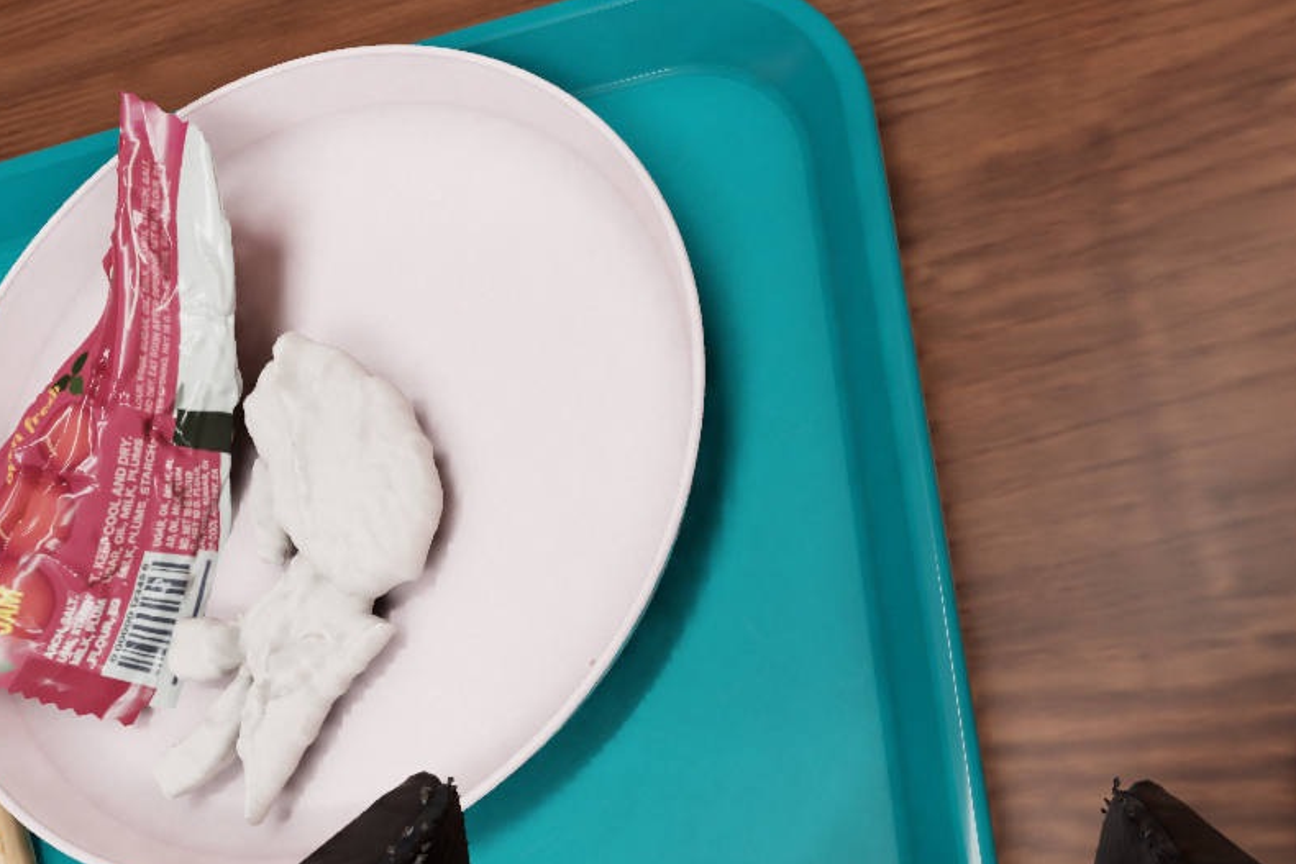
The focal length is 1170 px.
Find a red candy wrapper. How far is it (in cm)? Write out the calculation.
Position in the image: (79, 492)
Opposite edges: (30, 698), (223, 203)
Size in pixels = sqrt((223 - 30)^2 + (698 - 203)^2) = 531 px
True size ≈ 11.1 cm
Distance from the camera = focal length * true size / size in pixels = 1170 * 11.1 / 531 = 24.5 cm
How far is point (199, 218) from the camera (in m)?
0.25
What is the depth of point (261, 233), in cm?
28.5
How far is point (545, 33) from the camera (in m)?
0.27
